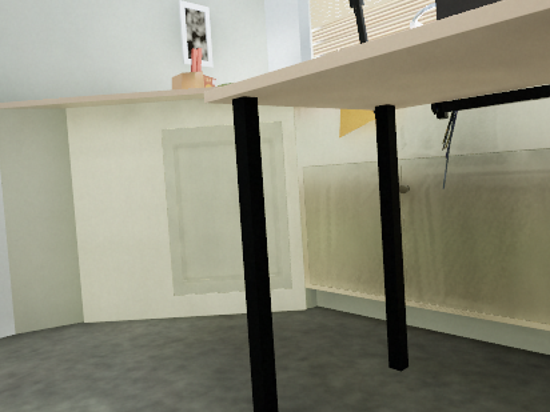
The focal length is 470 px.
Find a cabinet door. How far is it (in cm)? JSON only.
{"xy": [501, 206], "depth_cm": 137.3}
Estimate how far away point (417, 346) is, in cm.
150.8
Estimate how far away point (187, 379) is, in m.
1.371
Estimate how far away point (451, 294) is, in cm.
150.6
